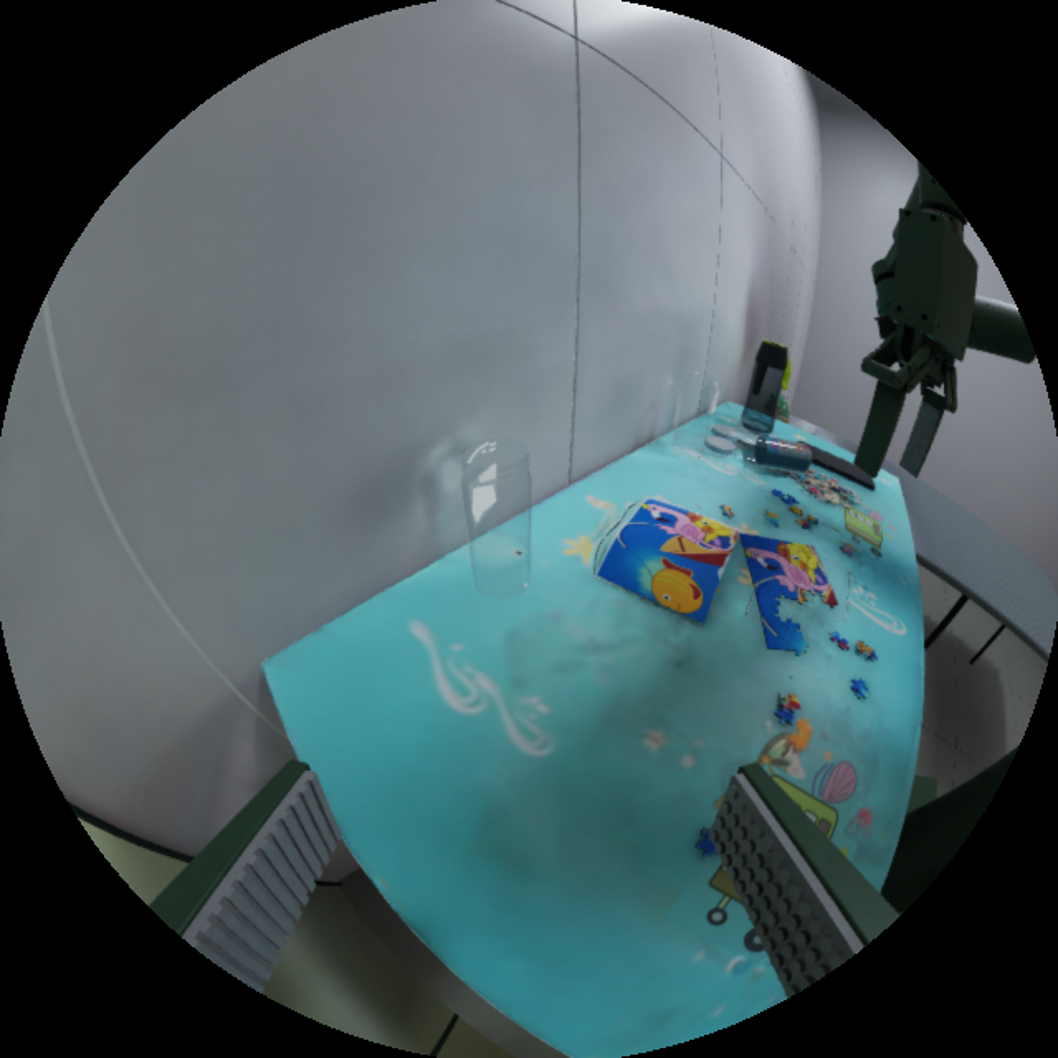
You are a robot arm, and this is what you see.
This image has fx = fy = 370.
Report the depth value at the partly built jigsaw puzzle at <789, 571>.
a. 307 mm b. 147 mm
a
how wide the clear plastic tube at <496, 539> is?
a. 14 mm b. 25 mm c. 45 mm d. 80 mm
c
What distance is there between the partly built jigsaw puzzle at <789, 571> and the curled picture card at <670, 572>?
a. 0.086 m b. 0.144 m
b
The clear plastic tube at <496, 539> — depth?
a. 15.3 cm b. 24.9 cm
b
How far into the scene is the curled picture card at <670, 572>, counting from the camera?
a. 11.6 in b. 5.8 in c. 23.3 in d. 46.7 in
a
